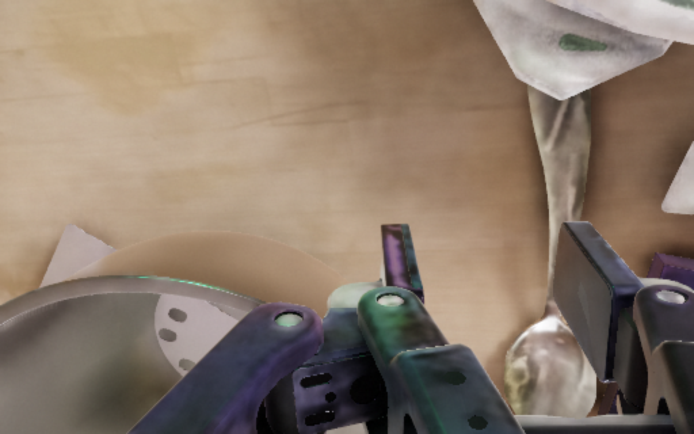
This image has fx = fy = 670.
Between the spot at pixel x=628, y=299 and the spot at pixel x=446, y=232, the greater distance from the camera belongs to the spot at pixel x=446, y=232.
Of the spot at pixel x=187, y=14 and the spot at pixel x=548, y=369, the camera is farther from the spot at pixel x=548, y=369.
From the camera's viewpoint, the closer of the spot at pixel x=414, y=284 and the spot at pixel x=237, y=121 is the spot at pixel x=414, y=284.
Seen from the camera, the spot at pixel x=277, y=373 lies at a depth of 106 mm.
